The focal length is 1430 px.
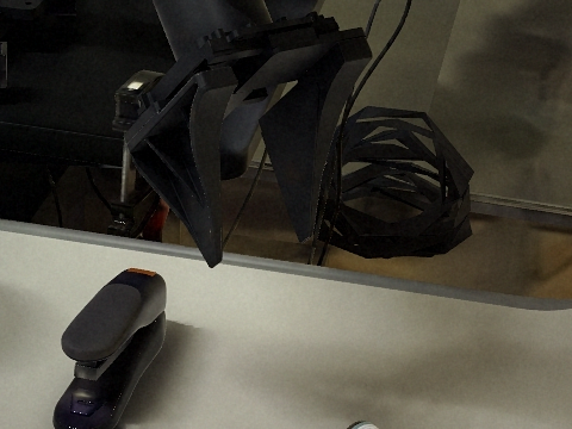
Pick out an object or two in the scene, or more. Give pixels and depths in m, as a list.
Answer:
- black stapler [126,319]: 0.852 m

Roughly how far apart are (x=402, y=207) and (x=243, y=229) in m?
0.32

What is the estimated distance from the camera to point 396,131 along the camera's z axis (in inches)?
103.79

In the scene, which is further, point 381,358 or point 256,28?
point 381,358

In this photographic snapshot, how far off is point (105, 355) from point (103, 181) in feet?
3.44

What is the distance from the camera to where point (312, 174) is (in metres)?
0.80

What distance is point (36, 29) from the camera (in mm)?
1302

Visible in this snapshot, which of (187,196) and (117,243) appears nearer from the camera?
(187,196)

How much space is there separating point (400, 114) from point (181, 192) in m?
1.86

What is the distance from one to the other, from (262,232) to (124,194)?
4.797ft

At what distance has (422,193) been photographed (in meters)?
2.66

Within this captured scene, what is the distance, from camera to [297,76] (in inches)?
31.13

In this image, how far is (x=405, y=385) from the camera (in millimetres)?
911

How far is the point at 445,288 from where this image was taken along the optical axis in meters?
1.03

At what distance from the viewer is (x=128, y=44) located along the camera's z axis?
1.28 metres

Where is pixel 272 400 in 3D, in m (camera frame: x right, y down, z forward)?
(-0.008, 0.116, 0.887)

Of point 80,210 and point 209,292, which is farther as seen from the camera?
point 80,210

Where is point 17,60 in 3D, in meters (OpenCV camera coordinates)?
(-0.233, -0.134, 1.236)
